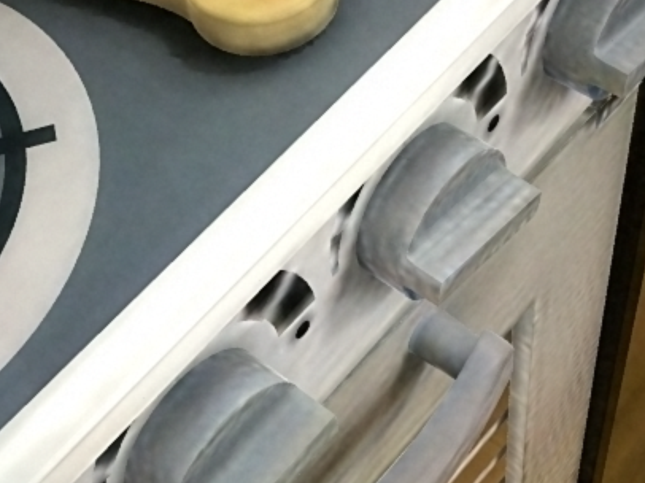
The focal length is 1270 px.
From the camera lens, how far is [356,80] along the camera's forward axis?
0.231 m

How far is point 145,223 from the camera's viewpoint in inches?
8.55

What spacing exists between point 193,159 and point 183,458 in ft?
0.185

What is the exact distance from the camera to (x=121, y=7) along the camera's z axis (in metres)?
0.248

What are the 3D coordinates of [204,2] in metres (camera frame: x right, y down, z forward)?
(-0.022, -0.044, 0.232)

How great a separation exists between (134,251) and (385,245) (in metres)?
0.072

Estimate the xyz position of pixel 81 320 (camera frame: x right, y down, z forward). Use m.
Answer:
(-0.039, 0.013, 0.207)

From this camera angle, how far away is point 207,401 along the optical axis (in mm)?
240

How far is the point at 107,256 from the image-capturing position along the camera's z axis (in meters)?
0.214

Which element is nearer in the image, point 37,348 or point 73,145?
point 37,348

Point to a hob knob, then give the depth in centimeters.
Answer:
[208, 469], 24.7 centimeters

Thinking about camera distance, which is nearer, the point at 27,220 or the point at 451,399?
the point at 27,220

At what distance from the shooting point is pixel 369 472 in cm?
37.2

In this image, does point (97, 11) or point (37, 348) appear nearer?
point (37, 348)

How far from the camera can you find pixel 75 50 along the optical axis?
0.242m

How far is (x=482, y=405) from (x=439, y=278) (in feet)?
0.231

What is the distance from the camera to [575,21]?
29.5 centimetres
